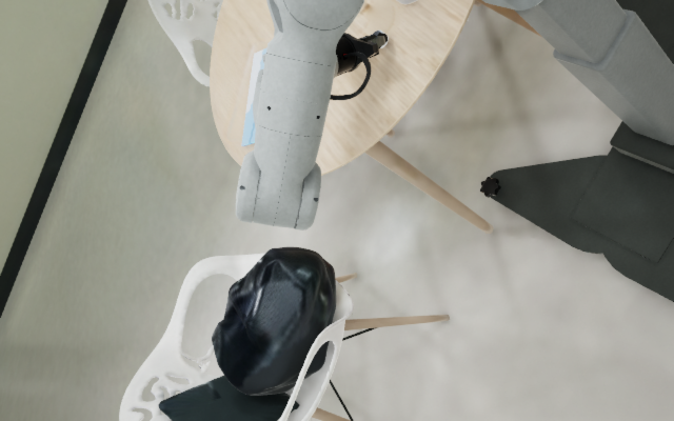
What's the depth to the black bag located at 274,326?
about 149 cm

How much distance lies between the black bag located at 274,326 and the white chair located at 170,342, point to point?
about 46 cm

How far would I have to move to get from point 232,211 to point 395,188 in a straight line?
about 106 cm

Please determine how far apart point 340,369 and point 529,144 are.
about 108 cm

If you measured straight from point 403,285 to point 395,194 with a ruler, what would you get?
about 35 cm

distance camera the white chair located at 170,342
about 175 cm

